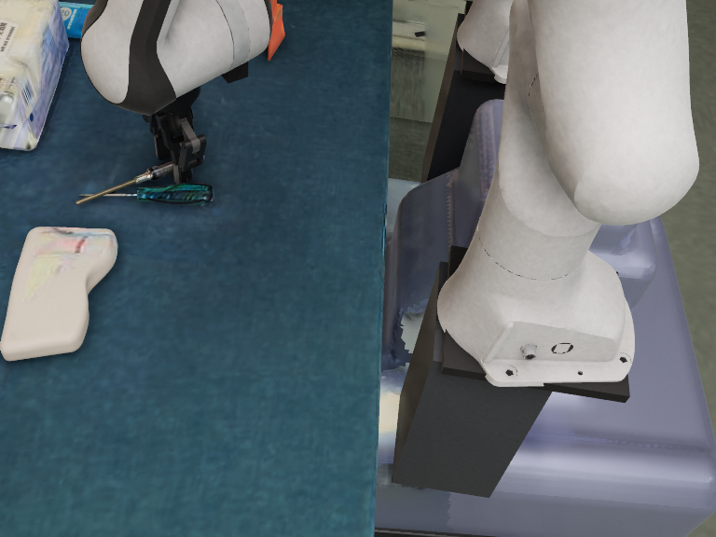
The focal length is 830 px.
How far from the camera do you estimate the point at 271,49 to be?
1178 mm

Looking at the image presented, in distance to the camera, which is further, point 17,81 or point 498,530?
point 498,530

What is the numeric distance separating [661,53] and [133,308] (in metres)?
0.595

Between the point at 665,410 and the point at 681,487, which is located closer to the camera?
the point at 681,487

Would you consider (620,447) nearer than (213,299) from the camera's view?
No

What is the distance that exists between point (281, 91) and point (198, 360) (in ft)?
1.435

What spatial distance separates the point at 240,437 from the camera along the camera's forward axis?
0.832m

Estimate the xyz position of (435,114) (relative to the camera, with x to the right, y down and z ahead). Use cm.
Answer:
(13.4, -26.6, 143.6)

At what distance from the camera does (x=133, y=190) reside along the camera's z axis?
101.2cm

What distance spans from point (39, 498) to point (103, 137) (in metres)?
0.476

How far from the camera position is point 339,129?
111.5 centimetres

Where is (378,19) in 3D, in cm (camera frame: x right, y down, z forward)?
(3.1, -38.0, 127.0)

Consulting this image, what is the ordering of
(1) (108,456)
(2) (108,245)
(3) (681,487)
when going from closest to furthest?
(1) (108,456)
(2) (108,245)
(3) (681,487)

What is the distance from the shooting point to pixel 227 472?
808 millimetres

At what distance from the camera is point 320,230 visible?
100.5 centimetres

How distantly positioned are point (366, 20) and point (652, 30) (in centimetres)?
75.5

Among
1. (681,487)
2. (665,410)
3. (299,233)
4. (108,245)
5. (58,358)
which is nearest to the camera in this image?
(58,358)

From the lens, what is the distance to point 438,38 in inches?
81.08

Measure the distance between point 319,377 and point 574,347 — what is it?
0.893ft

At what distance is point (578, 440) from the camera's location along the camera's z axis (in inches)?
49.41

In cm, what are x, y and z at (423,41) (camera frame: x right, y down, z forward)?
(16.1, -55.5, 204.0)

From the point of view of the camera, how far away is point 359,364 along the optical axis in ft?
2.945

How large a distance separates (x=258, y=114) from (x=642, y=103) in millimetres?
634
